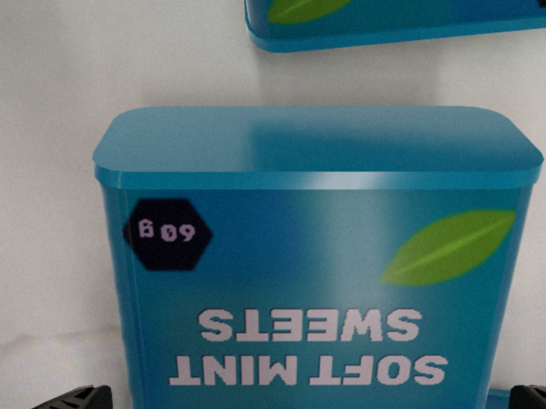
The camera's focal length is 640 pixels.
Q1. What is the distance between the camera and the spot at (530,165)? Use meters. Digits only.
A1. 0.116

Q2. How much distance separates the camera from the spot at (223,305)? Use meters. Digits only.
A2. 0.128

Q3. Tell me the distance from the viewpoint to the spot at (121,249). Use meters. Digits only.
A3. 0.123

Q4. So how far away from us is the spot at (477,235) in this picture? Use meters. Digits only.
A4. 0.121

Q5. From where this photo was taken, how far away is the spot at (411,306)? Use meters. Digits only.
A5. 0.128

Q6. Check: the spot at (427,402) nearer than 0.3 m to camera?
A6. Yes.

